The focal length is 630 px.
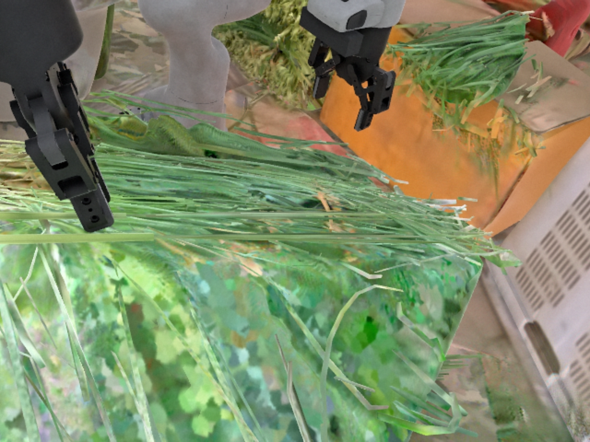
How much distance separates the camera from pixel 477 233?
2.031 ft

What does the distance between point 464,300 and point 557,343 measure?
0.607 m

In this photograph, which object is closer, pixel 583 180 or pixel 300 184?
pixel 300 184

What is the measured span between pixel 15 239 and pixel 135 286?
0.287ft

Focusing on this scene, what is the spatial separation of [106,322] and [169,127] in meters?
0.352

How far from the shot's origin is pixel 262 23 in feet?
4.928

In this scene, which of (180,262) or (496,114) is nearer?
(180,262)

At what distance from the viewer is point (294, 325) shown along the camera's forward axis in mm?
487

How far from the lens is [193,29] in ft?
3.392

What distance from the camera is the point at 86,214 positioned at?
16.90 inches

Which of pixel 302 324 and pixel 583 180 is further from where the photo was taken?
pixel 583 180

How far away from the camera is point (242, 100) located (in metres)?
1.480

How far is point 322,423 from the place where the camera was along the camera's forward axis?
469 millimetres

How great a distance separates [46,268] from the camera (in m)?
0.423

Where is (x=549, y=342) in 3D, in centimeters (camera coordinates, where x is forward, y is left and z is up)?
(109.3, -43.8, -20.9)

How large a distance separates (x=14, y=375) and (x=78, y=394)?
0.046m

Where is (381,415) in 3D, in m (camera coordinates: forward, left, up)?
(0.500, -0.068, -0.155)
